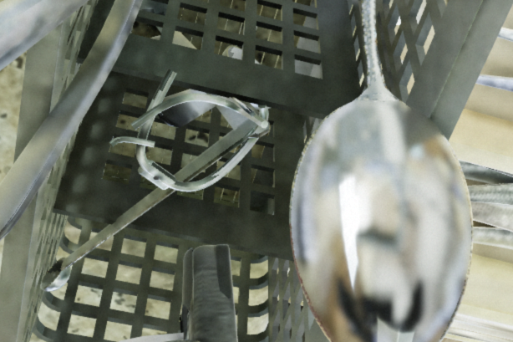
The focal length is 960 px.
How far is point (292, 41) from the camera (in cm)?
30.3
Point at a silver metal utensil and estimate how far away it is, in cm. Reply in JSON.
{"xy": [190, 107], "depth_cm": 29.1}
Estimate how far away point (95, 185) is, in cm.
31.1
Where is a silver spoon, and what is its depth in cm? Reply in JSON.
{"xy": [410, 187], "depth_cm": 20.4}
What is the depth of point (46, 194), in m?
0.268
